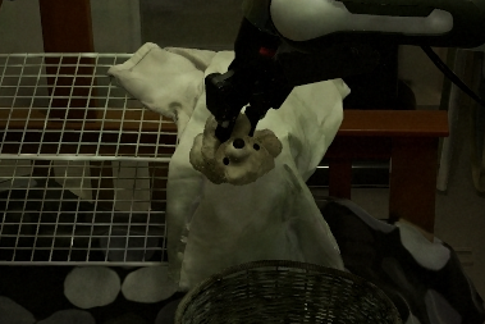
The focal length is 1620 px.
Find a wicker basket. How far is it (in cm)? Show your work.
Location: (188, 310)
Opposite edges: (188, 291), (382, 291)
Size in pixels = 382 − 188 = 194 px
Physical size ≈ 24.5 cm
Depth = focal length × physical size ÷ size in pixels = 1620 × 24.5 ÷ 194 = 204.6 cm
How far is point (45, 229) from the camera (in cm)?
259.2
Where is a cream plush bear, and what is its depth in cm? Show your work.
Location: (242, 158)
Opposite edges: (203, 132), (268, 172)
Size in pixels = √((268 − 203)² + (172 − 132)²) = 76 px
Physical size ≈ 9.9 cm
Depth = focal length × physical size ÷ size in pixels = 1620 × 9.9 ÷ 76 = 211.0 cm
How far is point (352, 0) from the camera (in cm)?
167.6
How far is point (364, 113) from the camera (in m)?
2.64
